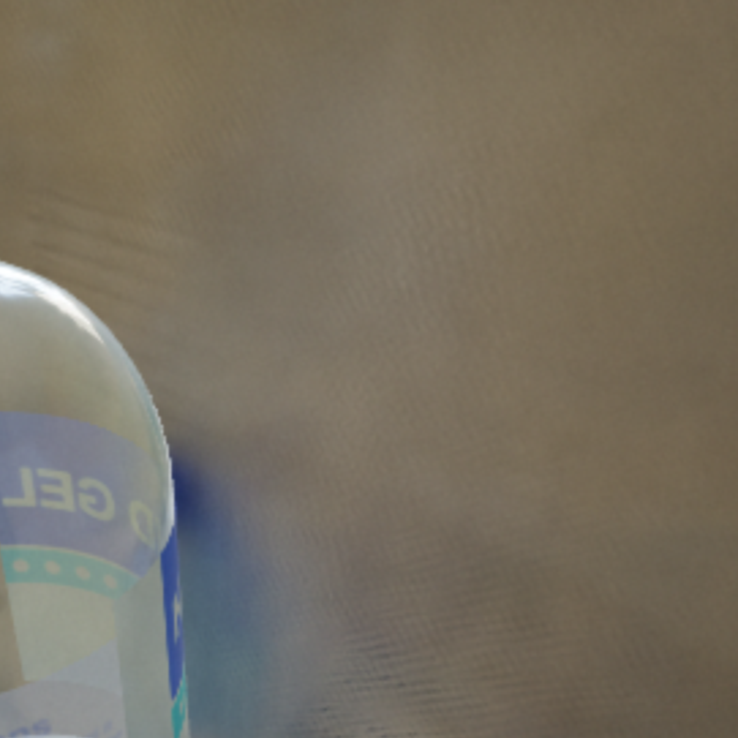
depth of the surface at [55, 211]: 21.1 cm
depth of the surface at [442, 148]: 15.3 cm
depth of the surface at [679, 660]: 15.7 cm
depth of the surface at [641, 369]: 14.6 cm
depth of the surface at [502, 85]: 14.5 cm
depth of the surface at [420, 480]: 17.6 cm
